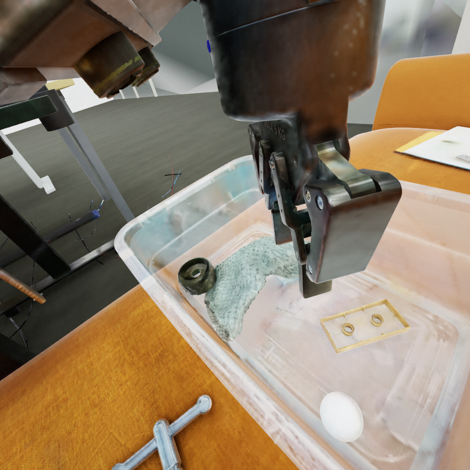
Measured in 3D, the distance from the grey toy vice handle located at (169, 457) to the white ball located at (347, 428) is 17.3 cm.
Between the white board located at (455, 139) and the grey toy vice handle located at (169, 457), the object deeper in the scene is the white board.
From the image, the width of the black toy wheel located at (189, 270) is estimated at 5.7 cm.
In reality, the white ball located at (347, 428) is 3.5 cm wide.
